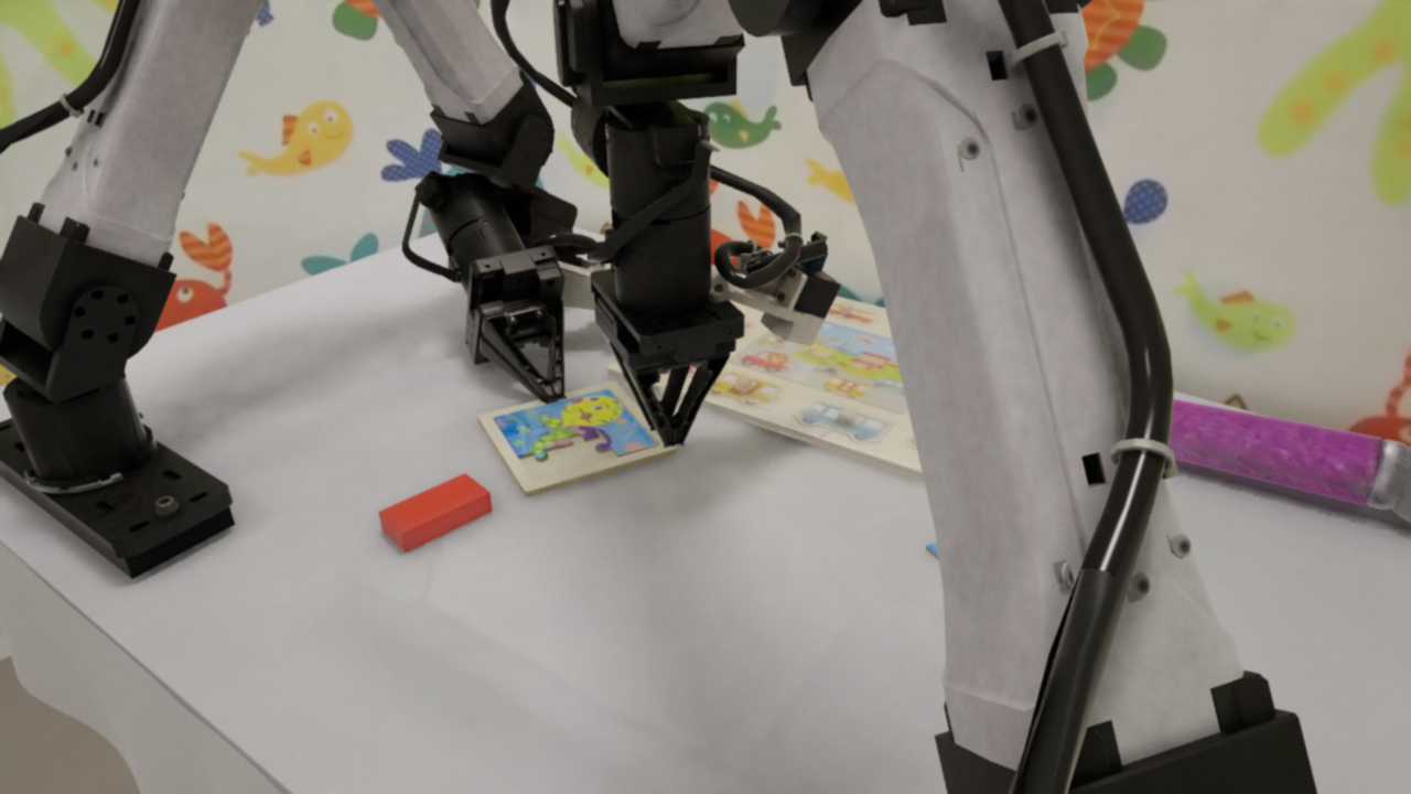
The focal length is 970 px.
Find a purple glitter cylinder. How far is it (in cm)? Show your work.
Position in the image: (1295, 451)
Edge pixels: (1285, 486), (1302, 423)
Apparent size = √((1302 - 1285)² + (486 - 423)²) = 65 px
Physical size ≈ 4.0 cm
Distance = focal length · physical size / apparent size = 970 · 4.0 / 65 = 59.7 cm
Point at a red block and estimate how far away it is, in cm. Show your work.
Position in the image: (474, 502)
Edge pixels: (386, 534), (487, 489)
Apparent size = √((487 - 386)² + (534 - 489)²) = 111 px
Physical size ≈ 6.4 cm
Distance = focal length · physical size / apparent size = 970 · 6.4 / 111 = 55.9 cm
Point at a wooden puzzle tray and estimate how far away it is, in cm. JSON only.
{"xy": [572, 459], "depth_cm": 65.3}
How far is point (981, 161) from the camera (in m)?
0.238
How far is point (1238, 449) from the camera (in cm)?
60.9
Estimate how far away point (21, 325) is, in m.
0.551
